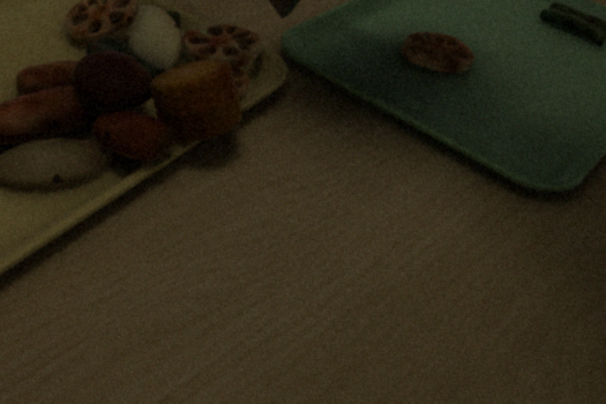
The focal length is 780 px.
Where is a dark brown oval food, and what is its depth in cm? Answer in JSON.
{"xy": [96, 69], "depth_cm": 43.5}
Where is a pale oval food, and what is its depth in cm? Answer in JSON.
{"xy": [42, 166], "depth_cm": 40.3}
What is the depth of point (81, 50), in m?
0.521
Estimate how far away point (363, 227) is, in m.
0.421
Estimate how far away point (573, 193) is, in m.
0.474
